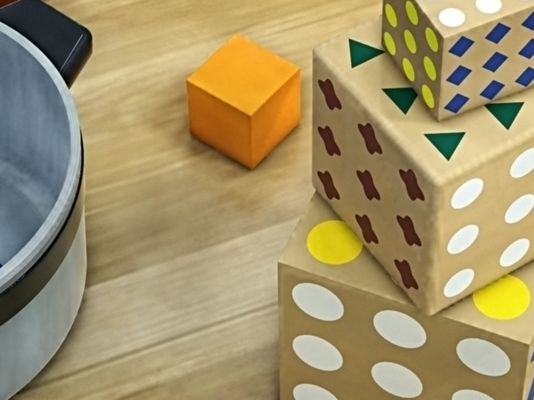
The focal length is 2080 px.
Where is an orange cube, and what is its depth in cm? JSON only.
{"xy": [244, 100], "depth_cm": 63.4}
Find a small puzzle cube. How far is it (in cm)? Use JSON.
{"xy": [454, 53], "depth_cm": 48.1}
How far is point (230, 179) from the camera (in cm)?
64.7
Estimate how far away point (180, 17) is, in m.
0.693
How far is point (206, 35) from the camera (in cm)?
68.8
